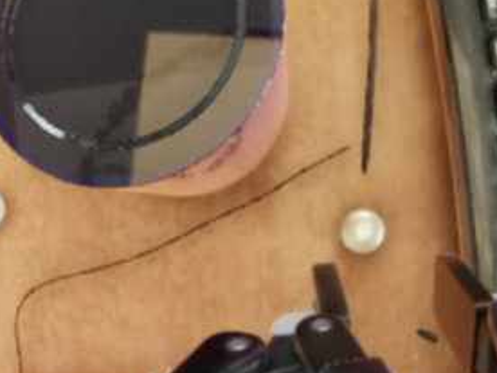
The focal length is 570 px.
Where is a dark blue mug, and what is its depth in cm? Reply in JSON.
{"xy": [81, 85], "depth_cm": 12.9}
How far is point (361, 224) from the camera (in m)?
0.21
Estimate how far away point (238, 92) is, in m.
0.13
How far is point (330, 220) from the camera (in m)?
0.22
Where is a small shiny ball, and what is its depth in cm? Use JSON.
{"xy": [357, 235], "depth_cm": 21.5}
